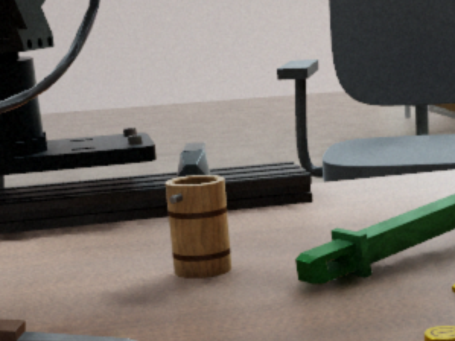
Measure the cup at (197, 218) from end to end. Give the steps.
Physical span ≈ 5.6 cm
Edge pixels: (194, 175), (203, 278)
Span in pixels = sqrt((203 - 194)^2 + (278 - 175)^2) = 103 px
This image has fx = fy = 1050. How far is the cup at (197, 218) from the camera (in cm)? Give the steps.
Depth = focal length * physical span / span in pixels = 1050 * 5.6 / 103 = 57.1 cm
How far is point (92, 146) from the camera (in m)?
0.687
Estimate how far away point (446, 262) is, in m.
0.548
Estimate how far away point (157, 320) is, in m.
0.475
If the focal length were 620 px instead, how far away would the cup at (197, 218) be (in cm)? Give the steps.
Depth = focal length * physical span / span in pixels = 620 * 5.6 / 103 = 33.7 cm
